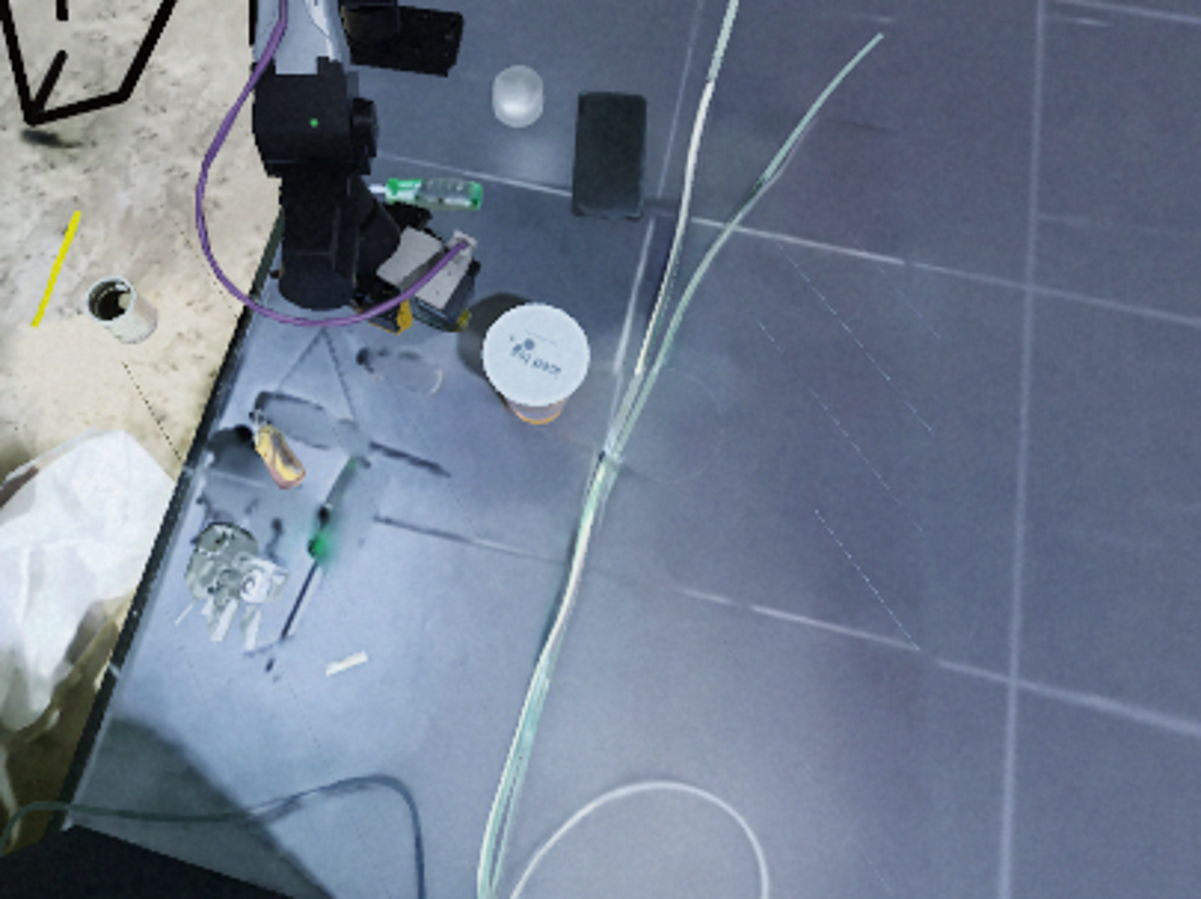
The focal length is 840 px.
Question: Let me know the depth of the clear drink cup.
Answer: 70.0 cm

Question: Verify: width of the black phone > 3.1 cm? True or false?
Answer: true

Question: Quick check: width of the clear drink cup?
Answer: 8.8 cm

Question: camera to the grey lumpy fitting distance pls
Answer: 73.9 cm

